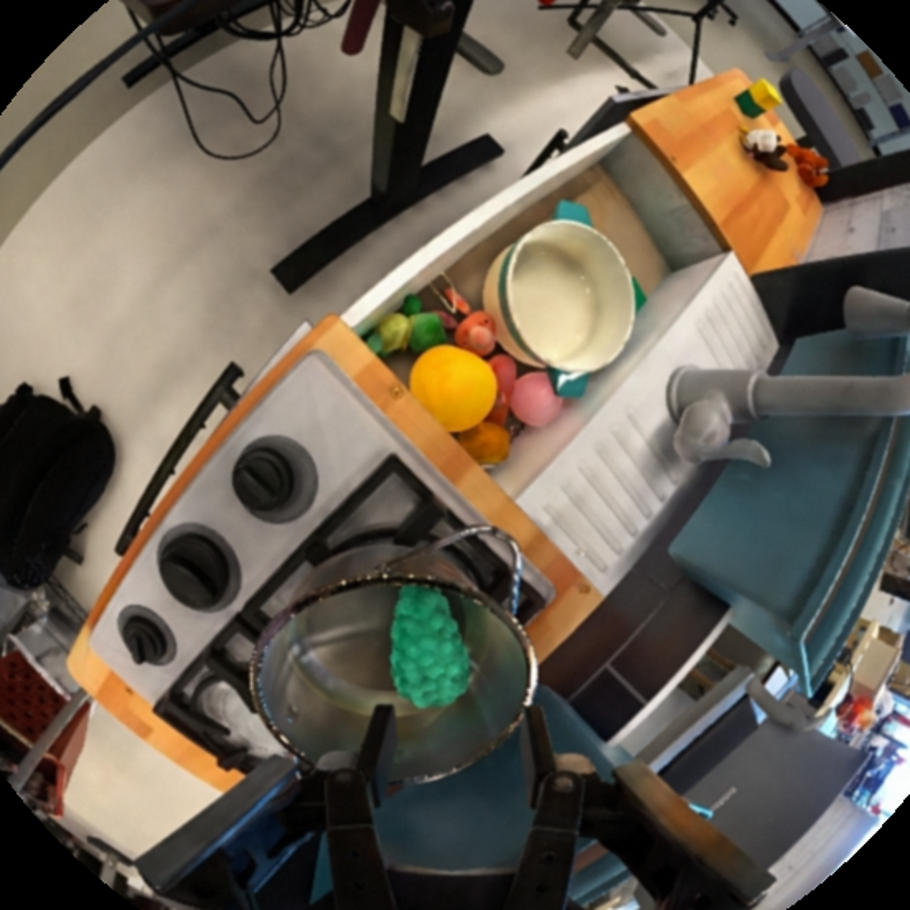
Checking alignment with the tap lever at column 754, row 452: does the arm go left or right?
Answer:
For the tap lever at column 754, row 452, it's right.
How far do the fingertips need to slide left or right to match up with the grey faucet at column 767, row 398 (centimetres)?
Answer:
Should be 19.1cm to the right.
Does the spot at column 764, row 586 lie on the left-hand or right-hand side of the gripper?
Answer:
From what I can see, right.
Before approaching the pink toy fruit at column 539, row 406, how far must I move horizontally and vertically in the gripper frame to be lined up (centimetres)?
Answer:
Go 6.2cm to the right and 13.1cm up.
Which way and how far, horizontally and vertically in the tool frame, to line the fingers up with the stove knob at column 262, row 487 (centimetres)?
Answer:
The gripper should go 9.8cm to the left and 8.2cm up.
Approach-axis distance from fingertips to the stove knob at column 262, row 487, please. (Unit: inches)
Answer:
2.2in from the fingertips.
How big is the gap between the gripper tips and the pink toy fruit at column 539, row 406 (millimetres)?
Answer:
229mm.
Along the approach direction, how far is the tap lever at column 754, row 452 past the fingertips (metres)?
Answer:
It's 0.053m.
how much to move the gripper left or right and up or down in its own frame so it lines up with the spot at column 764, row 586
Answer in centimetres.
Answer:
To center the spot at column 764, row 586 on the tool axis, the gripper moves 15.1cm to the right and 3.4cm up.
